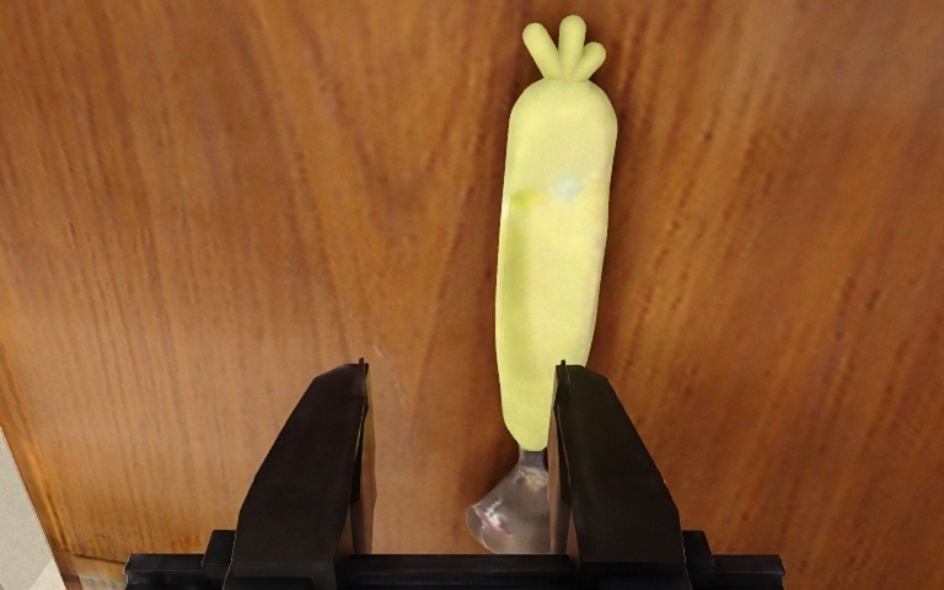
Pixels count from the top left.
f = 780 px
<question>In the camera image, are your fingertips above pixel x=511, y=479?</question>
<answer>Yes.</answer>
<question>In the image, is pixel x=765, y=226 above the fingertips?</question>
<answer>Yes.</answer>
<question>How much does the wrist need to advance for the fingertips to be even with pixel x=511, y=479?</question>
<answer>2.2 cm from the fingertips.</answer>
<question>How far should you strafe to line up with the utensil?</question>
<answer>That's 2.1 cm right.</answer>
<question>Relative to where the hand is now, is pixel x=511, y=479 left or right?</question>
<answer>Right, judging by the image.</answer>
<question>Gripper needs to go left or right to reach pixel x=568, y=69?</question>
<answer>That's right.</answer>
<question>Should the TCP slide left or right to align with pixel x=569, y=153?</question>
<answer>For pixel x=569, y=153, it's right.</answer>
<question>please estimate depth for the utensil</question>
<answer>14.9 cm.</answer>
